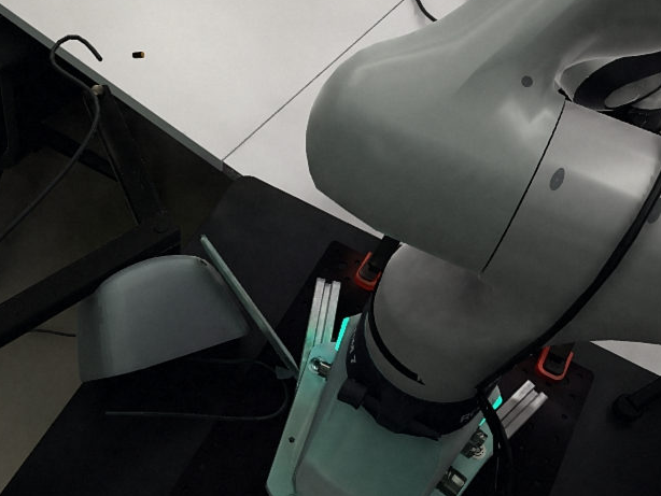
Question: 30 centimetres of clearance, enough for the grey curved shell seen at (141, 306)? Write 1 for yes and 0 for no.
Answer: 1

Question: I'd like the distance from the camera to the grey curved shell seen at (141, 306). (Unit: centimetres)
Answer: 69.7 centimetres

